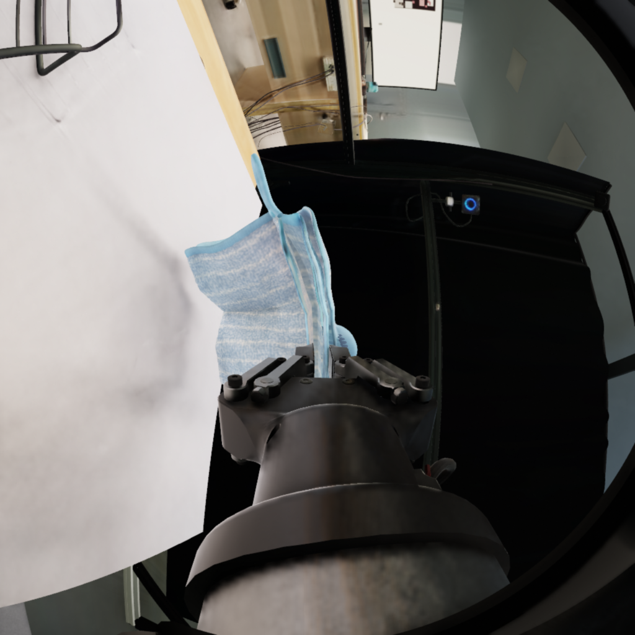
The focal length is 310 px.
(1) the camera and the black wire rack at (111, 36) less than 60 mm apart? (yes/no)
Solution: no
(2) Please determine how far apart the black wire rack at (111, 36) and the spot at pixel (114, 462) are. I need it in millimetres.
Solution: 287
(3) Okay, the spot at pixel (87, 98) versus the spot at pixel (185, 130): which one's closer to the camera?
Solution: spot at pixel (87, 98)
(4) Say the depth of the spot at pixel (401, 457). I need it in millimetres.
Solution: 75
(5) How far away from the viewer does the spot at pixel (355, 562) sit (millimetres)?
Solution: 32
